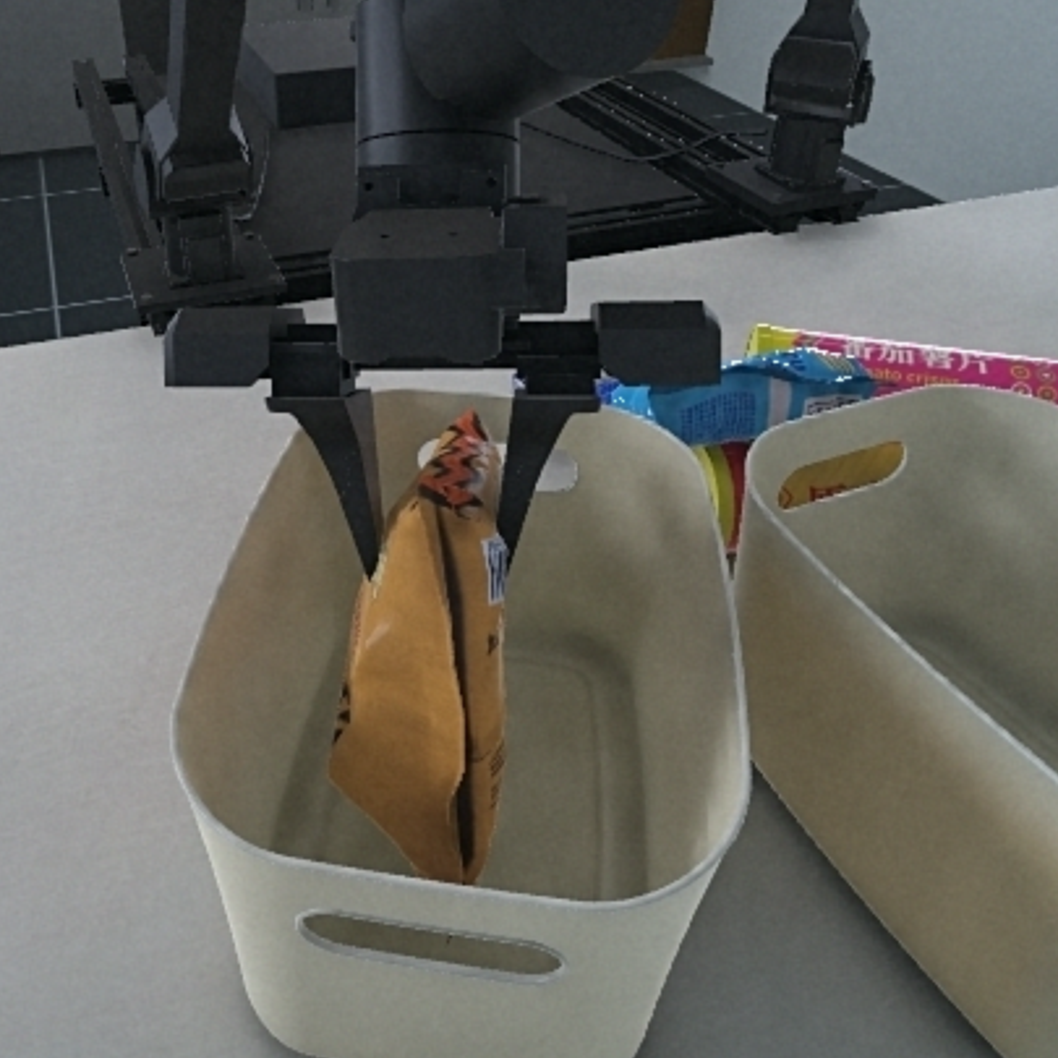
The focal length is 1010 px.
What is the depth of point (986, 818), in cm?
33.5
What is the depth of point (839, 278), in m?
0.905
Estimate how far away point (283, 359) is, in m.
0.348
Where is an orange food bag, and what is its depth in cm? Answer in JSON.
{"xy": [411, 615], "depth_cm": 33.2}
